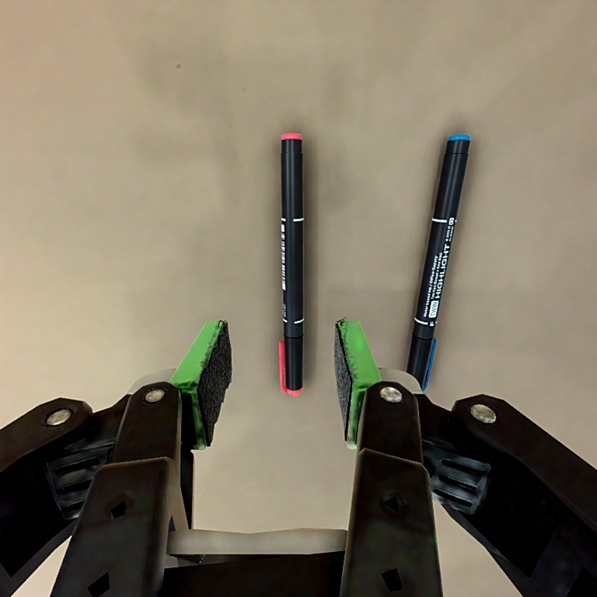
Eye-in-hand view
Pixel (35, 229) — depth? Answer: 15.2 cm
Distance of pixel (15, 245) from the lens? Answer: 15.5 cm
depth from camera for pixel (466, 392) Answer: 18.8 cm
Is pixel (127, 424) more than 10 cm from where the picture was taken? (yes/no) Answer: no
